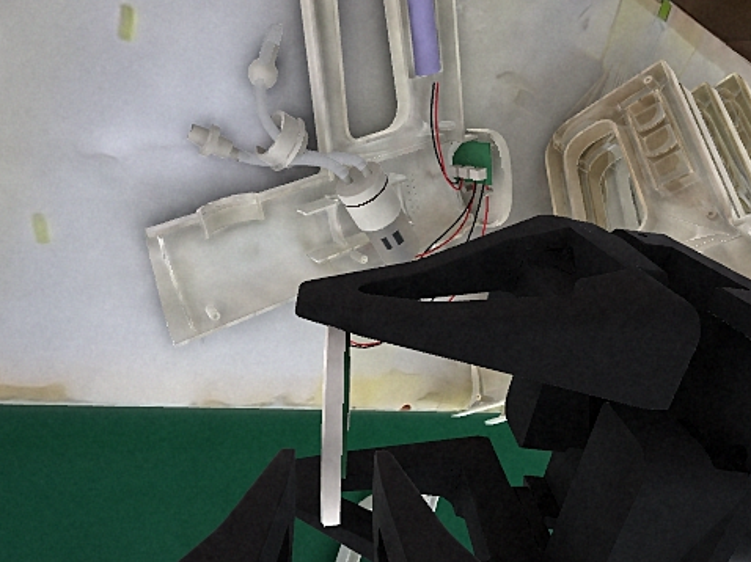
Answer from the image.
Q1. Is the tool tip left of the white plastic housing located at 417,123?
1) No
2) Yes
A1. 2

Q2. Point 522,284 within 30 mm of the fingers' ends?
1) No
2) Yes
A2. 1

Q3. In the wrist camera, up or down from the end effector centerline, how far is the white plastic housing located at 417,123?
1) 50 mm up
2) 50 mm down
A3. 1

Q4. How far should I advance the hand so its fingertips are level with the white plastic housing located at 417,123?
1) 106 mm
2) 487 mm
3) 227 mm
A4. 3

